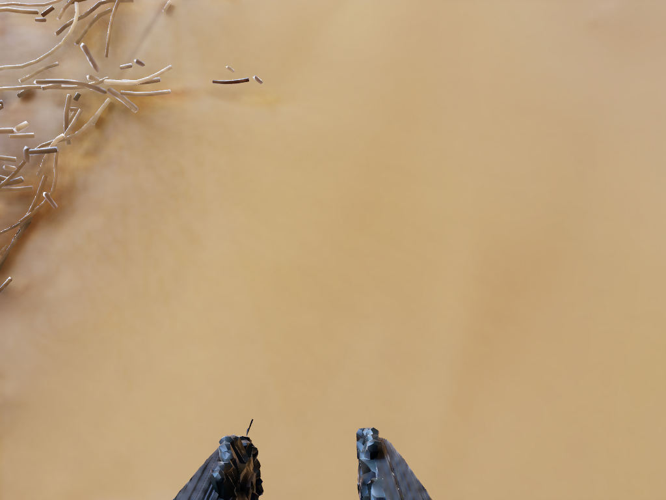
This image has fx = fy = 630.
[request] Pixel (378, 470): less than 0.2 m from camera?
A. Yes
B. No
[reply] A
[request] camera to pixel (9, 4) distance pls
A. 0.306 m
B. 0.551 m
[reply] A
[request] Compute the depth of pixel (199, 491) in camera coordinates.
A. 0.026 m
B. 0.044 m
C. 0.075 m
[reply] C
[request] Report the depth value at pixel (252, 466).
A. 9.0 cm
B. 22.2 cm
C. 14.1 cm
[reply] A
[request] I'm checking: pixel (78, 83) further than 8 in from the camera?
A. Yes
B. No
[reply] A
